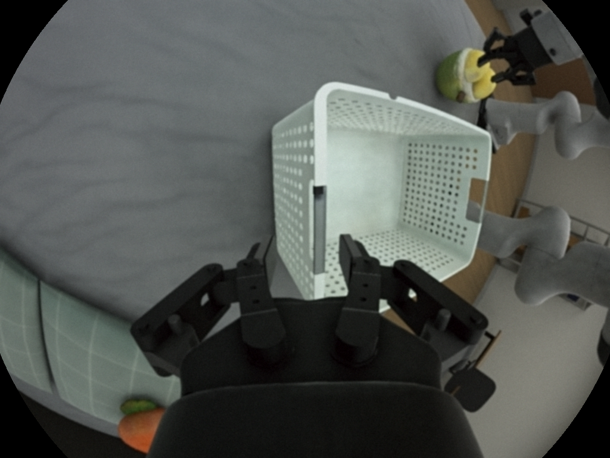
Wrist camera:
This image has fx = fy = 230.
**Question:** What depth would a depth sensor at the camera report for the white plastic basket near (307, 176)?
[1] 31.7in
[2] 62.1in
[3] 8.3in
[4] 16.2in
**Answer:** [3] 8.3in

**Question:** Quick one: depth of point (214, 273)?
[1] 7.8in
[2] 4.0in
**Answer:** [2] 4.0in

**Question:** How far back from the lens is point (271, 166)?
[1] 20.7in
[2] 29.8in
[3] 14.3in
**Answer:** [3] 14.3in

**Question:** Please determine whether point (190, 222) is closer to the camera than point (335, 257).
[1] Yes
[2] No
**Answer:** [1] Yes

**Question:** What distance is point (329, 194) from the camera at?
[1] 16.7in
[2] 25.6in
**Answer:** [1] 16.7in

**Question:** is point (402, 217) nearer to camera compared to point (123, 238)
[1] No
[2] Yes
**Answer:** [1] No

